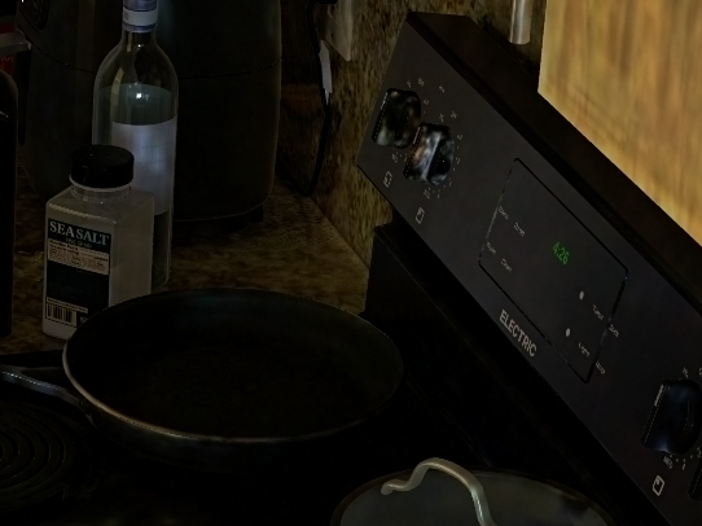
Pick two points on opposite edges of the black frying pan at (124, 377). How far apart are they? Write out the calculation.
True span: about 32.1 cm
Opposite edges: (8, 380), (406, 380)
Span in the image = 406 - 8 = 398 px
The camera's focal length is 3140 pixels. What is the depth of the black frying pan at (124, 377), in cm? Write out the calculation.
Depth = focal length * true span / span in the image = 3140 * 32.1 / 398 = 253.3 cm
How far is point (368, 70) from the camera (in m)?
2.907
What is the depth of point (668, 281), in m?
2.164
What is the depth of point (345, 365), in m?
2.600
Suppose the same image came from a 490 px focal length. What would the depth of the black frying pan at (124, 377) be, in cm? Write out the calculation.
Depth = focal length * true span / span in the image = 490 * 32.1 / 398 = 39.5 cm
